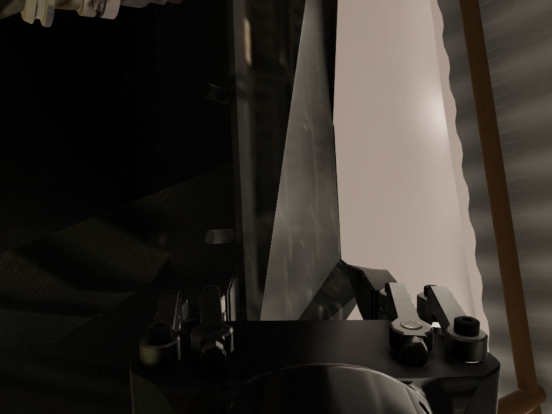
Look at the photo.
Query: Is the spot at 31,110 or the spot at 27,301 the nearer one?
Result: the spot at 27,301
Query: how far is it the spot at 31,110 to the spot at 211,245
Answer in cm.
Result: roughly 35.6 centimetres
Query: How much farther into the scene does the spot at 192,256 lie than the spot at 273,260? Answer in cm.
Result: roughly 12.6 centimetres
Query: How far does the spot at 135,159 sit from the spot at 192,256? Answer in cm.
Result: roughly 34.9 centimetres
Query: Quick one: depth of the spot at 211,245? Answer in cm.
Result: roughly 34.5 centimetres
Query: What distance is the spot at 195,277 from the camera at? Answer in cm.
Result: roughly 34.8 centimetres
